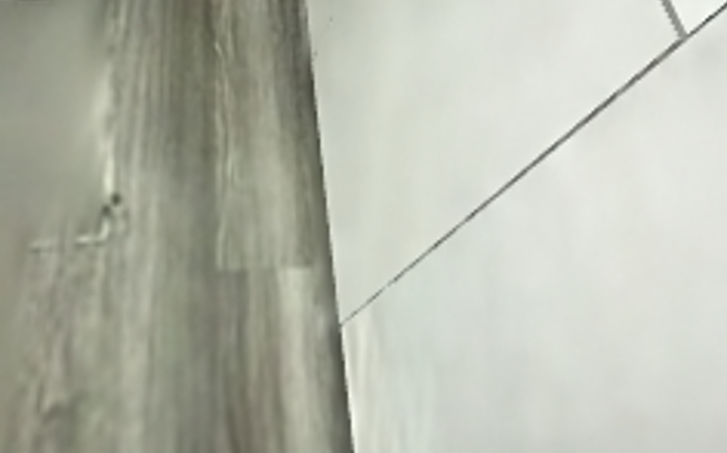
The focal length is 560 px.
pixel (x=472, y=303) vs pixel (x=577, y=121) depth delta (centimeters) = 12.2
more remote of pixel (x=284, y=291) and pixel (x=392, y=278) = pixel (x=284, y=291)
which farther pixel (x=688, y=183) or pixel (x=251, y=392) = pixel (x=251, y=392)
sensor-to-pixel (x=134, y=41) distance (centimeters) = 90.2
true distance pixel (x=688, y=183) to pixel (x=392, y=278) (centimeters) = 35.8
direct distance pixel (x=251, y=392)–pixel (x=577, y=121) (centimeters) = 58.9
